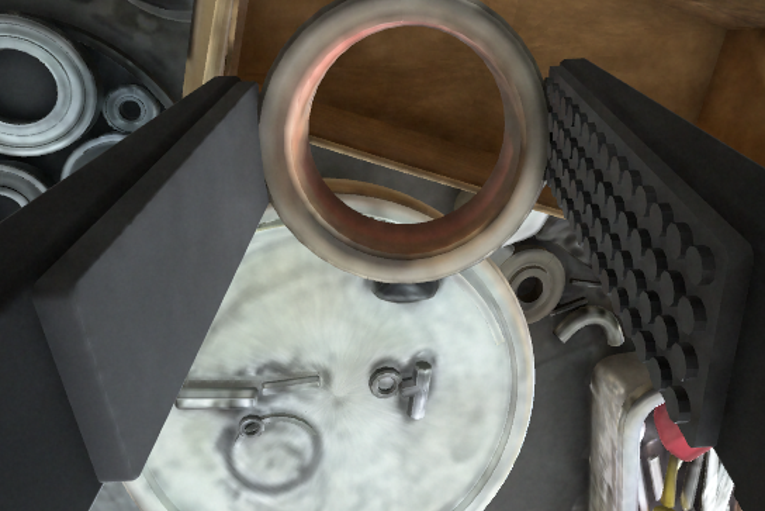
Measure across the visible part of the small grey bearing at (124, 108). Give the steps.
True size ≈ 1.9 cm
Edges: (106, 121), (150, 91)
Size in the image = √((150 - 106)² + (121 - 91)²) = 53 px
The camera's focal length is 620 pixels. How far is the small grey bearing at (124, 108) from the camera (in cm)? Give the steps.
Distance from the camera = focal length × true size / size in the image = 620 × 1.9 / 53 = 22.2 cm
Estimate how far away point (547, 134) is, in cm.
10.2
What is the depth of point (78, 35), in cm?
21.1
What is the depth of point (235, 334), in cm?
15.3
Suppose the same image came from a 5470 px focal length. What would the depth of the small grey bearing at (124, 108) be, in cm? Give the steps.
Distance from the camera = focal length × true size / size in the image = 5470 × 1.9 / 53 = 196.1 cm
